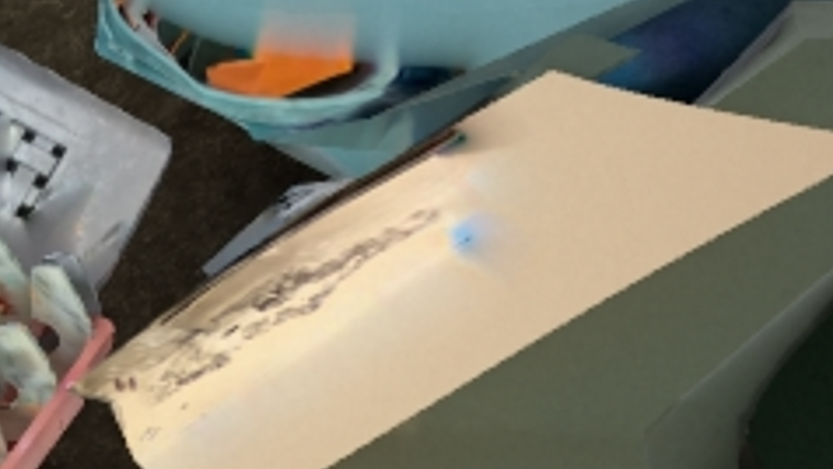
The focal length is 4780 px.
Operator: What depth does the camera see the cream rectangular panel at?
a. 2.25 meters b. 4.44 meters c. 1.61 meters d. 3.16 meters
Robot: b.
Operator: The length of the cream rectangular panel is what?
a. 0.66 meters b. 1.20 meters
Robot: a.
